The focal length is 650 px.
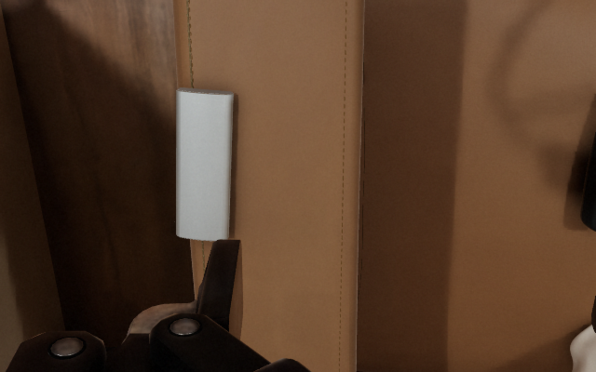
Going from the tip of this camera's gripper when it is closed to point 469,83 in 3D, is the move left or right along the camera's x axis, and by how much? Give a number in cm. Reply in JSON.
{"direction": "right", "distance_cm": 12.7}

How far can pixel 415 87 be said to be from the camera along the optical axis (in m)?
0.60

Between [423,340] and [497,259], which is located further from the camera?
[423,340]

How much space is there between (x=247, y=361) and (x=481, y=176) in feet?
1.82

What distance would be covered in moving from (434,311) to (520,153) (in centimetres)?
19.8

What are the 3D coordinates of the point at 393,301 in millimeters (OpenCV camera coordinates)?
(103, 125, 708)

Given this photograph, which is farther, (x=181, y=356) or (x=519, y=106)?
(x=519, y=106)

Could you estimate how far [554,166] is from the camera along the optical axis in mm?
611

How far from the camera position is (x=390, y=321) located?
721mm

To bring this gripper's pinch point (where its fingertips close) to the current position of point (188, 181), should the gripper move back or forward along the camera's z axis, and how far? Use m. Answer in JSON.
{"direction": "forward", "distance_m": 0.212}

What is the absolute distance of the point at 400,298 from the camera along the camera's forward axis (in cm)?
70.4

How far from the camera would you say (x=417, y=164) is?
63.1 centimetres

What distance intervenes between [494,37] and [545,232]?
200mm

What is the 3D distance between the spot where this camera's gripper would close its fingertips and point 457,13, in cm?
45.2

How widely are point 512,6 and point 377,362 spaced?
16.63 inches

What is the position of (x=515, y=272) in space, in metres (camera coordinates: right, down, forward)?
(0.221, 0.087, 0.664)

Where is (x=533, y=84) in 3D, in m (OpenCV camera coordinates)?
(0.210, -0.091, 0.585)

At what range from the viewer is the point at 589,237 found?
2.088 feet

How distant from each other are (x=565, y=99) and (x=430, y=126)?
0.12m

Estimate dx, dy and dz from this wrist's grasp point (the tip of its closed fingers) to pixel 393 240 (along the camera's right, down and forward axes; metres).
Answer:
(0.069, 0.037, 0.503)

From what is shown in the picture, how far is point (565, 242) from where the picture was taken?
641 mm

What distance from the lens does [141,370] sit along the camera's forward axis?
4.30 inches

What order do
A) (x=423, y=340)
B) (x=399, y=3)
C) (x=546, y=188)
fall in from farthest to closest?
(x=423, y=340), (x=546, y=188), (x=399, y=3)

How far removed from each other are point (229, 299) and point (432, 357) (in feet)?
2.16

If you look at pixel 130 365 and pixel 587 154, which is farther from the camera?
pixel 587 154

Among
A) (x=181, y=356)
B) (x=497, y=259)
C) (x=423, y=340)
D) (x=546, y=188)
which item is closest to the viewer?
(x=181, y=356)

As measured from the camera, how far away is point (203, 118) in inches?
14.46
